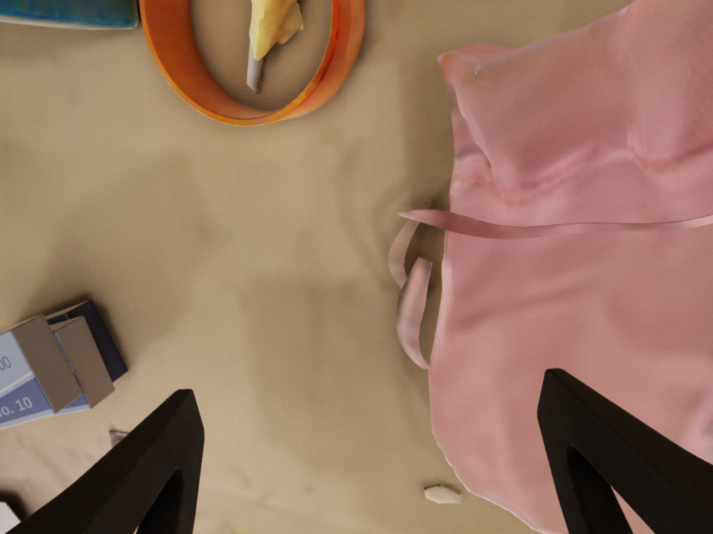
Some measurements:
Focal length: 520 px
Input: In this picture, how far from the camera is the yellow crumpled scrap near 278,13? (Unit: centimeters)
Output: 13.7 centimeters
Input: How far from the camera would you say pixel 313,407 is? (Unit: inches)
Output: 7.6 inches
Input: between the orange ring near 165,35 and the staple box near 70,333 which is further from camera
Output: the staple box
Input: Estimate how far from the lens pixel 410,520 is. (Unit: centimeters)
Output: 19.8 centimeters
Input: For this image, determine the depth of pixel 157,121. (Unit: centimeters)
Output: 17.1 centimeters
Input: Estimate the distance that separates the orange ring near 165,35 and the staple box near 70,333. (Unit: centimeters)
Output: 11.0 centimeters
